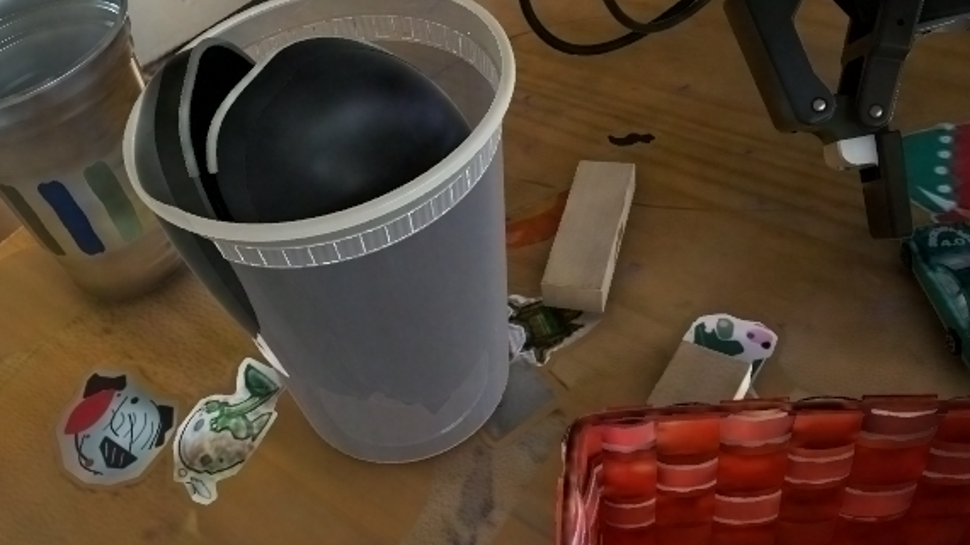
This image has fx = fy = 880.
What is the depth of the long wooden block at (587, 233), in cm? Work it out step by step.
True size ≈ 2.6 cm
Edges: (558, 226), (620, 243)
Size in the image = √((620 - 558)² + (243 - 226)²) = 64 px
Depth = focal length · true size / size in the image = 880 · 2.6 / 64 = 35.8 cm
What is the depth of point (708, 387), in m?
0.307
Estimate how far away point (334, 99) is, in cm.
21.5
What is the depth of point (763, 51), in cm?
31.4
